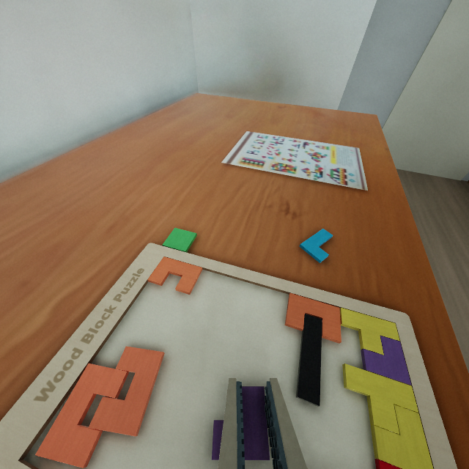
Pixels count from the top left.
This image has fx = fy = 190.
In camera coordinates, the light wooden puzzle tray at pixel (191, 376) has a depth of 14.1 centimeters.
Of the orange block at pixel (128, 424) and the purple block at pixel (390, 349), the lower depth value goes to the orange block.
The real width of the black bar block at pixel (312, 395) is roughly 1.7 centimeters.
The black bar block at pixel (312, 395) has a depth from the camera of 13.2 centimeters.
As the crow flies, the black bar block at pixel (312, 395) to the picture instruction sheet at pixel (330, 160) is 37.5 centimeters.
